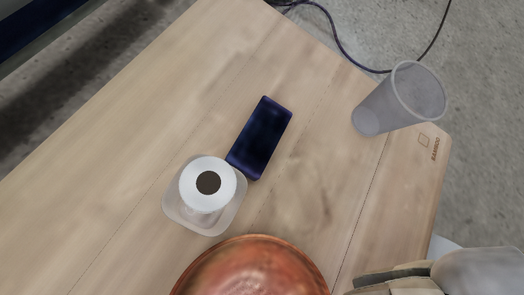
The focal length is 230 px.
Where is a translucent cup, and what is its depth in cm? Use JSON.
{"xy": [425, 89], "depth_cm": 39.2}
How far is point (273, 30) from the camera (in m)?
0.477
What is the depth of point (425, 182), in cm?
46.4
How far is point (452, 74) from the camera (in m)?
1.329
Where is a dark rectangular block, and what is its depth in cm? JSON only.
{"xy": [258, 132], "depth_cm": 37.1}
